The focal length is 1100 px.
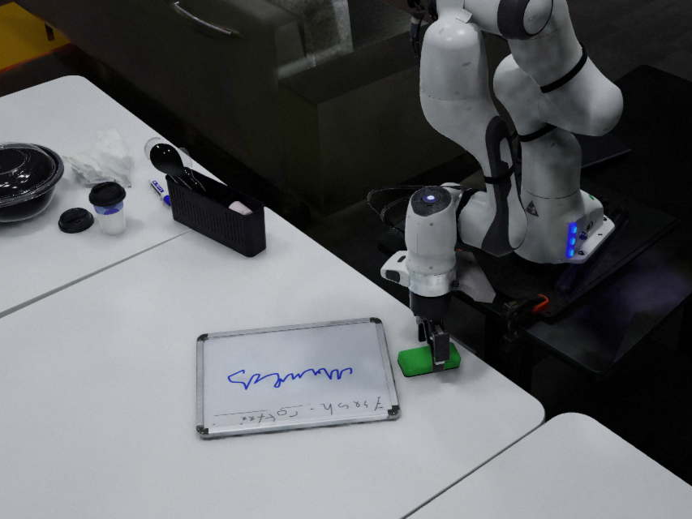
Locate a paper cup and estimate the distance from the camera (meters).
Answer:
(112,213), 2.391 meters

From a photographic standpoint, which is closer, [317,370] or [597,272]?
[317,370]

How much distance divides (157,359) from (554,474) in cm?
77.0

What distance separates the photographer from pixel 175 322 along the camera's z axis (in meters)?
2.182

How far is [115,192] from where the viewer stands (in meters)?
2.378

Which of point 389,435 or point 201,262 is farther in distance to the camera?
point 201,262

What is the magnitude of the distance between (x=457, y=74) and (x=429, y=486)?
67.0 cm

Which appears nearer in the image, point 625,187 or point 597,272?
point 597,272

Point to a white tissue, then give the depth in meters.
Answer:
(117, 159), 2.669 meters

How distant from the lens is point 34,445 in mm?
1924

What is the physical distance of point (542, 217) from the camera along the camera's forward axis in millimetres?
2109

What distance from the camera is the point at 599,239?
2.193 metres

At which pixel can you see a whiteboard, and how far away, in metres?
(279, 393), 1.992 metres

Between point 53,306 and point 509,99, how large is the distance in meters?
0.998

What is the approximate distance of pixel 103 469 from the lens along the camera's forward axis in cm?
187.1

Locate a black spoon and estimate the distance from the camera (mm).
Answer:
(169, 166), 2335 mm

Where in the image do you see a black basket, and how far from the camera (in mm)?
(195, 204), 2376 mm

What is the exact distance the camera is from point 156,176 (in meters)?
2.629

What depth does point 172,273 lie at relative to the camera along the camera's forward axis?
231.3 centimetres

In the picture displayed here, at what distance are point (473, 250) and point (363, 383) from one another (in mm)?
415

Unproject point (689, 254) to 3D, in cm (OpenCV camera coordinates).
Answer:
(69.4, -1.1, 223.4)

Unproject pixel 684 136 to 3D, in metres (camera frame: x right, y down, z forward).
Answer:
(0.799, -0.290, 2.607)
